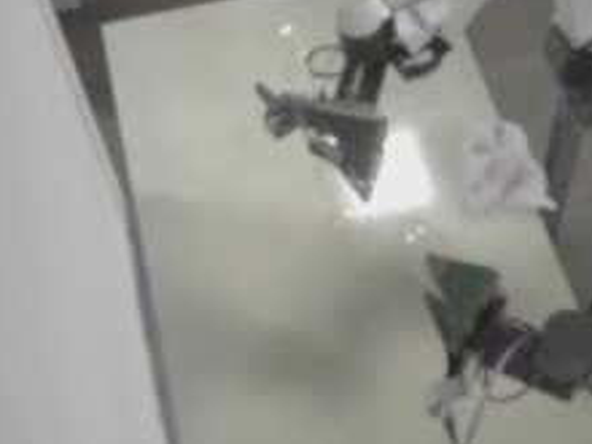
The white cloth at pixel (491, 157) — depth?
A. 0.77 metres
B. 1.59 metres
B. 1.59 metres
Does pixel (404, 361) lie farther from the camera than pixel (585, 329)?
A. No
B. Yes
B. Yes
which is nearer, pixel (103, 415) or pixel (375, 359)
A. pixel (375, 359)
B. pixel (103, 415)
B. pixel (103, 415)
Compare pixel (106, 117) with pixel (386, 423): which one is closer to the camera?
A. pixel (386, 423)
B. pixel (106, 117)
A. pixel (386, 423)
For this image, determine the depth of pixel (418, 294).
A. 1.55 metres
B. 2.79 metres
A. 1.55 metres
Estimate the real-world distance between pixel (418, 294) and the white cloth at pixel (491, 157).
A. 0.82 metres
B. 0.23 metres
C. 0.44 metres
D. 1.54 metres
B. 0.23 metres
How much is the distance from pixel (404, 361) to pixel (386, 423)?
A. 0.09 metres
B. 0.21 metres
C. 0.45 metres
A. 0.09 metres
